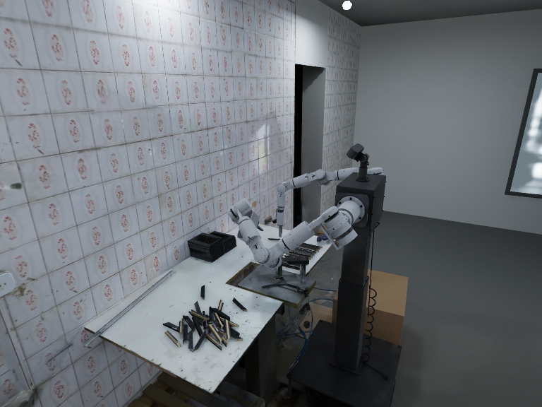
Between the surface at (x=363, y=377) and the surface at (x=125, y=104), the one that comes first in depth is the surface at (x=125, y=104).
Between the surface at (x=281, y=321) and the grey rectangular slab @ (x=260, y=276), the object deeper in the scene is the surface at (x=281, y=321).
The distance separating the surface at (x=192, y=151) and the grey rectangular slab @ (x=260, y=276) is roughly 0.83m.
In this photo, of the surface at (x=405, y=386) and the surface at (x=125, y=222), the one closer to the camera is the surface at (x=125, y=222).
The camera sees the surface at (x=192, y=151) at a depth of 1.94m.
In this image, the depth of the surface at (x=307, y=369) is roughly 1.96m.
The distance separating the surface at (x=405, y=386) and the surface at (x=281, y=321) is roughly 1.04m.
